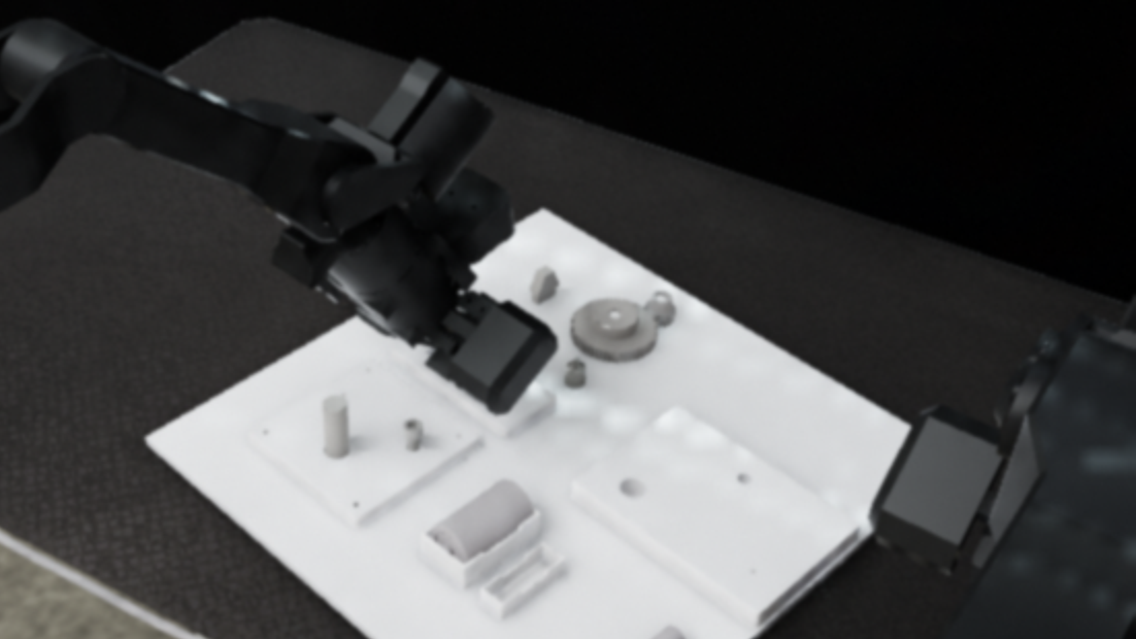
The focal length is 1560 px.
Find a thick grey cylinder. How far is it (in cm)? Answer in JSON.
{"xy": [481, 536], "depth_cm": 93.8}
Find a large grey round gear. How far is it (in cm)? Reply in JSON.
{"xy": [596, 332], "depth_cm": 111.3}
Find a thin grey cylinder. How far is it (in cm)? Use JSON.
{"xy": [673, 637], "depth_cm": 89.7}
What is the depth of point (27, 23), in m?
0.69
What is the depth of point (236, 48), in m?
1.44
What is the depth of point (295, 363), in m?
1.10
